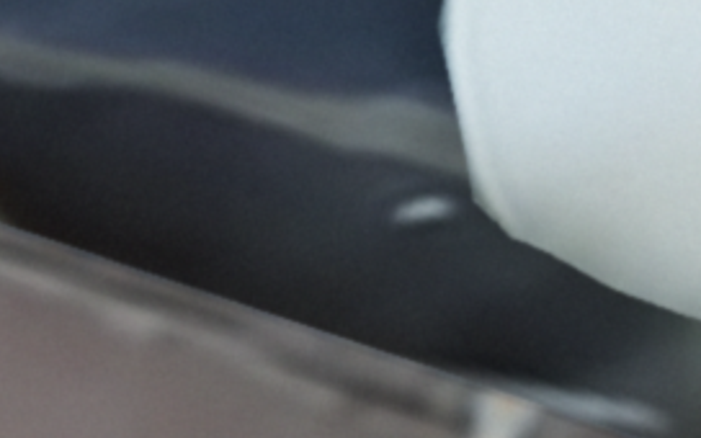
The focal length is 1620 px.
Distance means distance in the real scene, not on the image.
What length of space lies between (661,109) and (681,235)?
1.8cm

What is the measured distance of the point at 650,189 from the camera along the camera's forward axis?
0.646ft

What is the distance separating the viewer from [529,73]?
206 mm

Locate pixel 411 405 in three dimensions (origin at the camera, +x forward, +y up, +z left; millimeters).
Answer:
(156, -18, -6)

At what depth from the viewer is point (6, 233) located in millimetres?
175

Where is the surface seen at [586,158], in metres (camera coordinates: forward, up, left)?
(0.201, 0.008, -0.029)

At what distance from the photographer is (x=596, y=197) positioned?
198 mm

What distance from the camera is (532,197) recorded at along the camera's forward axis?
200 mm

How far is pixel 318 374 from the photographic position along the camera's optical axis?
0.159m

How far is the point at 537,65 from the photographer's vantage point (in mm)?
207

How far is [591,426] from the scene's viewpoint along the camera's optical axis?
15.3 cm

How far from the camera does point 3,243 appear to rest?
0.572ft

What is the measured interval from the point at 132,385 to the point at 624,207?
67 millimetres

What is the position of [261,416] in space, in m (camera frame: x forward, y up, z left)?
(0.158, -0.019, 0.009)
